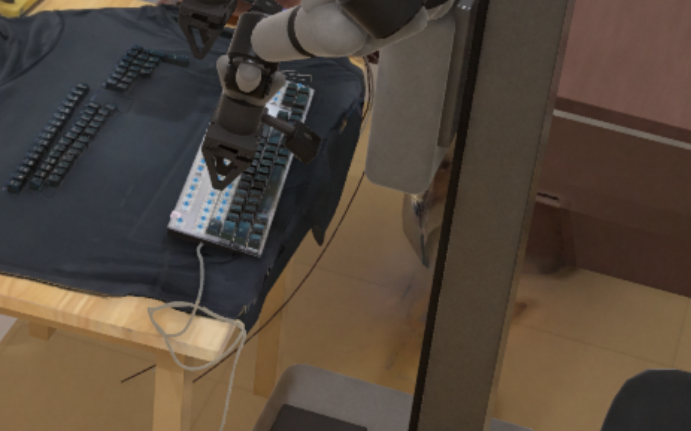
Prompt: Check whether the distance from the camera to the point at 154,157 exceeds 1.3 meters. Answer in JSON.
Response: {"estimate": true}

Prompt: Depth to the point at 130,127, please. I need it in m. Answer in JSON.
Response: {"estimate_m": 2.55}

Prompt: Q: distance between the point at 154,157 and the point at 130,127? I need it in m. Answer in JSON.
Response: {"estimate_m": 0.08}

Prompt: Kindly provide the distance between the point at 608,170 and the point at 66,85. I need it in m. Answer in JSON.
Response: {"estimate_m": 1.44}

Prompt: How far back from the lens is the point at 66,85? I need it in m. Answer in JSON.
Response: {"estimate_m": 2.62}

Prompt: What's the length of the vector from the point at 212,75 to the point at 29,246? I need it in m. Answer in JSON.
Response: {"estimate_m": 0.51}

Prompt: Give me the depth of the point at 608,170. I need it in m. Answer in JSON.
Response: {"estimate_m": 3.66}

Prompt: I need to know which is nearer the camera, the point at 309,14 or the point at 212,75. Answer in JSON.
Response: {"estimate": "point at 309,14"}

